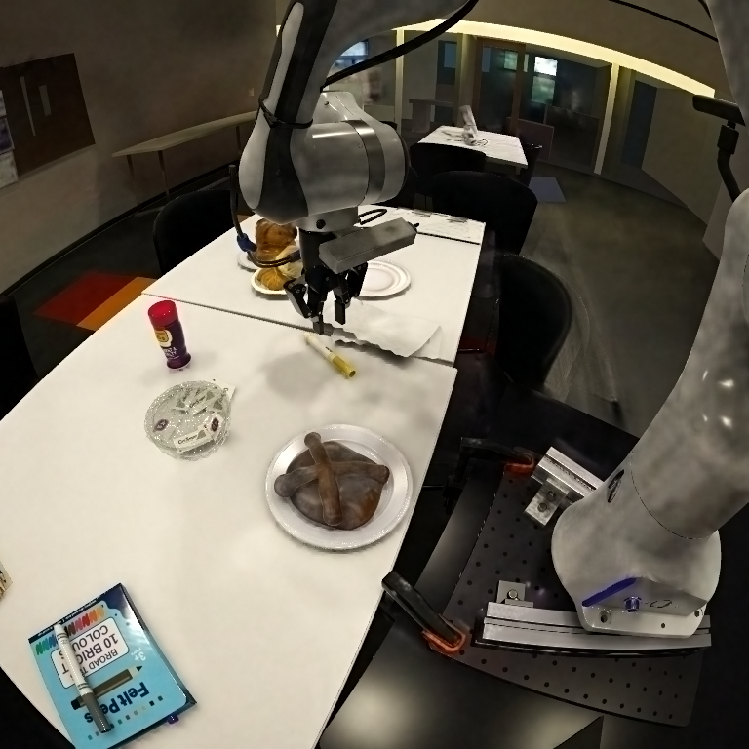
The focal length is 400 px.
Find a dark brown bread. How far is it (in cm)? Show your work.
Location: (313, 481)
Edges: (290, 463), (377, 507)
Size in pixels = √((377 - 290)² + (507 - 463)²) = 97 px
True size ≈ 12.4 cm
Distance = focal length · true size / size in pixels = 400 · 12.4 / 97 = 51.1 cm
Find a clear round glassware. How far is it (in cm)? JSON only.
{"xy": [175, 427], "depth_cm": 48.5}
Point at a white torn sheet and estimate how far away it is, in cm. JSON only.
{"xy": [425, 332], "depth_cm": 73.8}
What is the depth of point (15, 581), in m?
0.358
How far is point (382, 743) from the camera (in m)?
0.265
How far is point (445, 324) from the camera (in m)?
0.768
